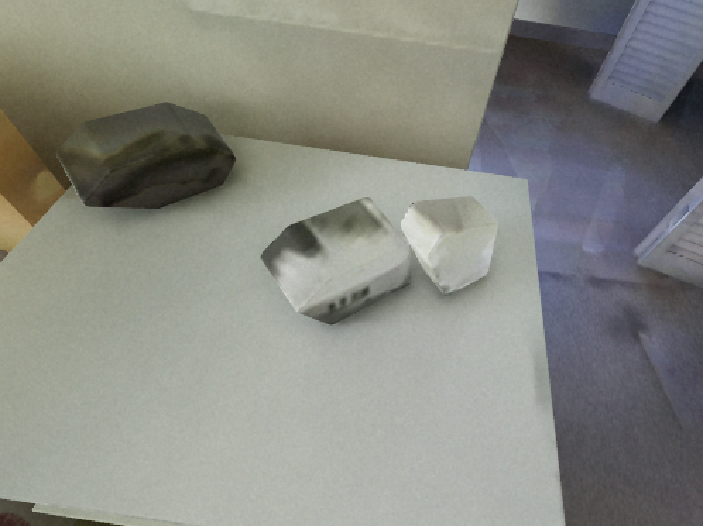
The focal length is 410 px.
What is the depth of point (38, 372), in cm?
28.7
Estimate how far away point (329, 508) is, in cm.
25.3
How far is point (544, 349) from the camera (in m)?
0.333
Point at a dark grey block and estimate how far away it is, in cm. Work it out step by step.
Pixel: (188, 157)
Endpoints: (135, 110), (158, 208)
Apparent size = √((158 − 135)² + (208 − 110)²) = 101 px
Physical size ≈ 9.6 cm
Distance = focal length × physical size / apparent size = 410 × 9.6 / 101 = 39.0 cm
